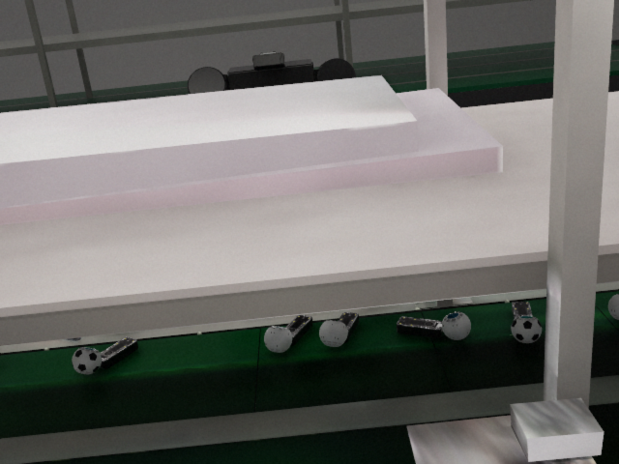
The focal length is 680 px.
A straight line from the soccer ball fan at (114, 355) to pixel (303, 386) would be 0.5 meters long.
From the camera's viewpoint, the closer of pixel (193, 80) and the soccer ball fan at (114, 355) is the soccer ball fan at (114, 355).
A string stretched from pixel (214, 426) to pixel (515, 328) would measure 0.7 meters.
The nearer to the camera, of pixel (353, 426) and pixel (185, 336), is pixel (353, 426).
